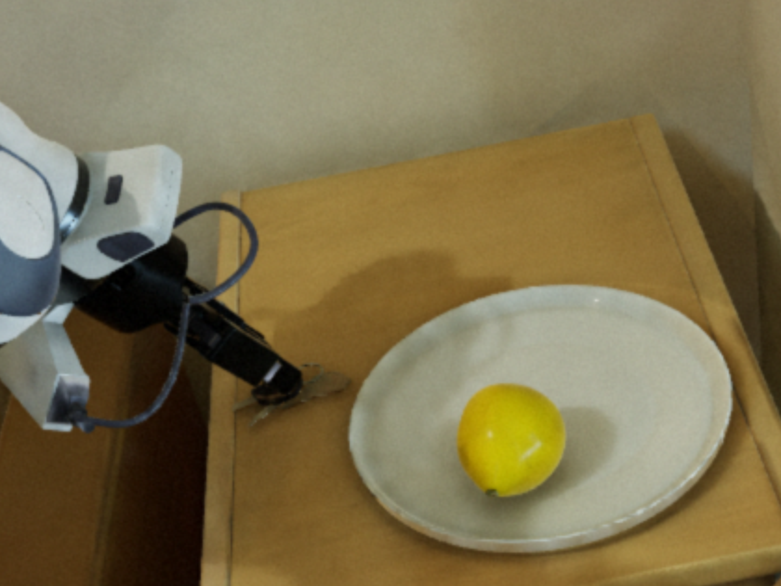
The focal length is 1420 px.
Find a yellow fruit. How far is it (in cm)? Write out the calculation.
Location: (510, 462)
Edges: (511, 383), (511, 494)
Apparent size = 494 − 383 = 111 px
Real size ≈ 7.1 cm
Depth = focal length × real size / apparent size = 1420 × 7.1 / 111 = 90.8 cm
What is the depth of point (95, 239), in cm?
84.2
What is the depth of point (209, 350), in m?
0.91
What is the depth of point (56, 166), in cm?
84.5
